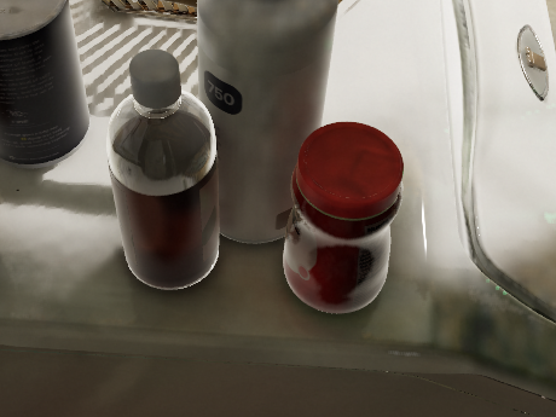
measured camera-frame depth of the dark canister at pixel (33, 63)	62cm
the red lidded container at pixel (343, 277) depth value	60cm
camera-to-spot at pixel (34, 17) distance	61cm
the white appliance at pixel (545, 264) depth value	73cm
